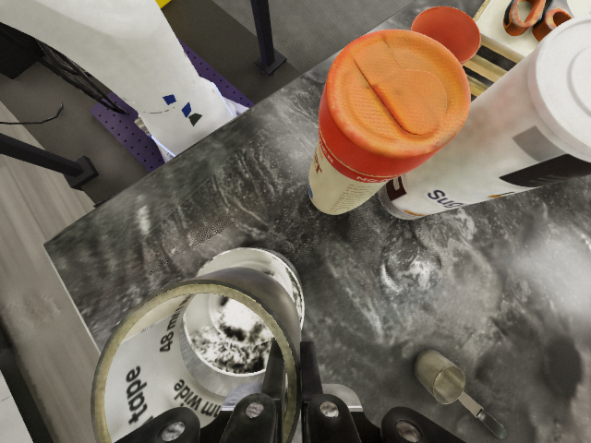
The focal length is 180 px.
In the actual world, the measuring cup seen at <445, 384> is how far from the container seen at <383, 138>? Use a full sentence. A string stretched from the measuring cup seen at <445, 384> to the container seen at <383, 138> would measure 28.9 cm.
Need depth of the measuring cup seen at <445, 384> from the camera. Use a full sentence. In camera coordinates, the measuring cup seen at <445, 384> has a depth of 21.2 cm.
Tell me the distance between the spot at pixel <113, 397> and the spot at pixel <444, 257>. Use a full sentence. Between the spot at pixel <113, 397> and the spot at pixel <444, 257>, the distance is 32.4 cm.
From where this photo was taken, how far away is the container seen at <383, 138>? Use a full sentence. The camera is separated from the container seen at <383, 138> by 8.8 cm.
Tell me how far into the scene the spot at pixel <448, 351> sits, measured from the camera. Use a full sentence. The spot at pixel <448, 351> lies at roughly 22.9 cm from the camera.
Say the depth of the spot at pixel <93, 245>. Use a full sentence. The spot at pixel <93, 245> lies at roughly 25.0 cm from the camera.
